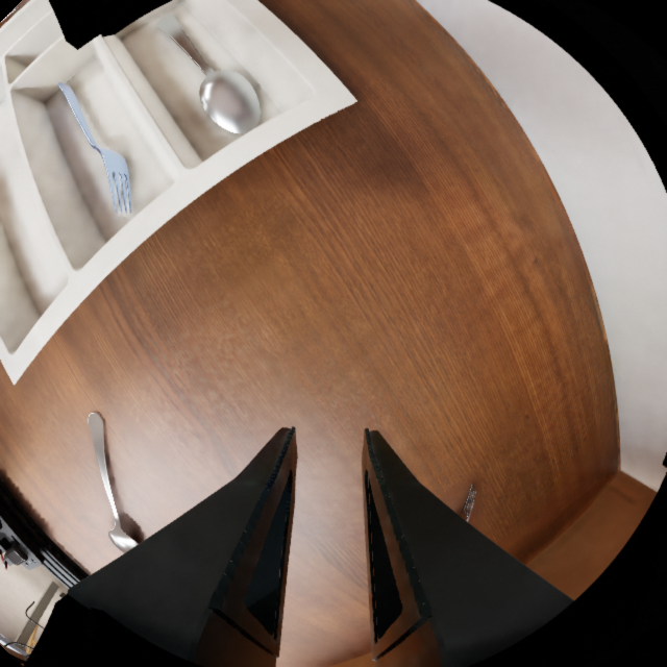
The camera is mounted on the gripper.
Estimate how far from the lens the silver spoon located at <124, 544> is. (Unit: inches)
8.7 inches
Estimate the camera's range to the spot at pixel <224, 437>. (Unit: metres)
0.239 metres
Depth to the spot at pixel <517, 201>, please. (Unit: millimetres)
242 millimetres
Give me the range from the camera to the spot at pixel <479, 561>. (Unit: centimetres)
3.5 centimetres
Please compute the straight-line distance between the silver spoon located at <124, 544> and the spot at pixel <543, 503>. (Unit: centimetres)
50.5 centimetres
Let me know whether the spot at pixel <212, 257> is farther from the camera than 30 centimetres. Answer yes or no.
No
